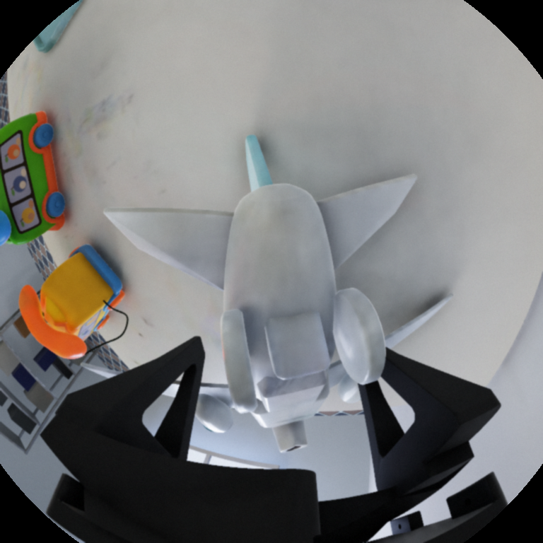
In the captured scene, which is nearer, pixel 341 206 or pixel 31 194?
pixel 341 206

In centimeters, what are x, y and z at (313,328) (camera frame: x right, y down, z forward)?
(1.3, 1.8, 7.0)

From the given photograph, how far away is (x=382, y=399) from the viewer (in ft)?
0.280

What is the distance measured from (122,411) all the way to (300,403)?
0.302 ft

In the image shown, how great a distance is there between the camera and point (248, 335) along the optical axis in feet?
0.249

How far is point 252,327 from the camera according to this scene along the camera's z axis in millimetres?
73

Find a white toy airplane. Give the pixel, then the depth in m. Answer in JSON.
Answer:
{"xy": [296, 341], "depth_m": 0.068}

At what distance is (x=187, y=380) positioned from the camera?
0.317ft

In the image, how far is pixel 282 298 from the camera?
68 millimetres

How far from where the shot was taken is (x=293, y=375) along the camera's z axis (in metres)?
0.064

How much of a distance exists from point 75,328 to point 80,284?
0.037 m

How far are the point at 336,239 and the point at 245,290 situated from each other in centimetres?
3.7

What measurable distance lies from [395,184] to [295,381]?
86 millimetres

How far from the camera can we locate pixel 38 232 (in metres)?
0.130

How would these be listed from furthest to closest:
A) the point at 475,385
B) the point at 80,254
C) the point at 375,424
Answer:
1. the point at 80,254
2. the point at 375,424
3. the point at 475,385

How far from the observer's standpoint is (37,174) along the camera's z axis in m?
0.114

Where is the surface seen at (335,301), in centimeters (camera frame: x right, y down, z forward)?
(2.2, 1.0, 7.7)

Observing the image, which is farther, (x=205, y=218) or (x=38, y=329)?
(x=38, y=329)
